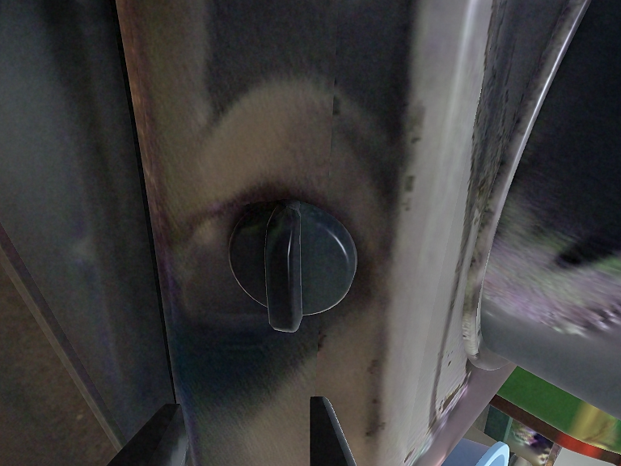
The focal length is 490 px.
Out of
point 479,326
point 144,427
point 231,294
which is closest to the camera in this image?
point 144,427

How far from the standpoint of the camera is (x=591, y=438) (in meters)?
0.495

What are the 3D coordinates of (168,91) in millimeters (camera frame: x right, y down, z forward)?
(-36, -36, 126)

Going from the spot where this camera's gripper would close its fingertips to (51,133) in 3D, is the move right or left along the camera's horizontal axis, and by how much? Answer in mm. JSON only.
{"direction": "left", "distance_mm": 68}

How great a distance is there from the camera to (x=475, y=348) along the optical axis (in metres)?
0.216

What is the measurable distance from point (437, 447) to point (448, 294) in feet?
0.357

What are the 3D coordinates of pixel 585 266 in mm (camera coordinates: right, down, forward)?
(92, 11, 163)

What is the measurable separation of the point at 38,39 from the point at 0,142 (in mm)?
32

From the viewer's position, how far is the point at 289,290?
0.129m

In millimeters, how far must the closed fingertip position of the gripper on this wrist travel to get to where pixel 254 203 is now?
63

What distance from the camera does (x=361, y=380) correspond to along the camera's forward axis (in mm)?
167

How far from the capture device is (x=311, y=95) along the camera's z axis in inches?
4.75

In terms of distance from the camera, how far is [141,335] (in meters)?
0.208

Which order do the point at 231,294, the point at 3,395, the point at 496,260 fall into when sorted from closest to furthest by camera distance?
the point at 231,294, the point at 496,260, the point at 3,395

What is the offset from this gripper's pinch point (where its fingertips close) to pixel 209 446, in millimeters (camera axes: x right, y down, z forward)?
(-27, 47, 98)

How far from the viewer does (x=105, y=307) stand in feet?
0.622

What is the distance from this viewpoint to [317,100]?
0.121 m

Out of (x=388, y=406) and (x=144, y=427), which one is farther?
(x=388, y=406)

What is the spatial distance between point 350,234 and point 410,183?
0.022m

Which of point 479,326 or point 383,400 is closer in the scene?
point 383,400

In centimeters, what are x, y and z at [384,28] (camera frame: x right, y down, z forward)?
(1.7, -4.7, 11.2)

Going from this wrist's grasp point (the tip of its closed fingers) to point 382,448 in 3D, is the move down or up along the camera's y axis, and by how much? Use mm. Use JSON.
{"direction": "down", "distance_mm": 45}

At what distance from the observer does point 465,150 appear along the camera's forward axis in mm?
134

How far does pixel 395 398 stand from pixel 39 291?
0.129 meters

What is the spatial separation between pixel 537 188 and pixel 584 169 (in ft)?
0.051

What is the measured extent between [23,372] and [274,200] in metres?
1.076

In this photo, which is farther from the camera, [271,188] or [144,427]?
[271,188]
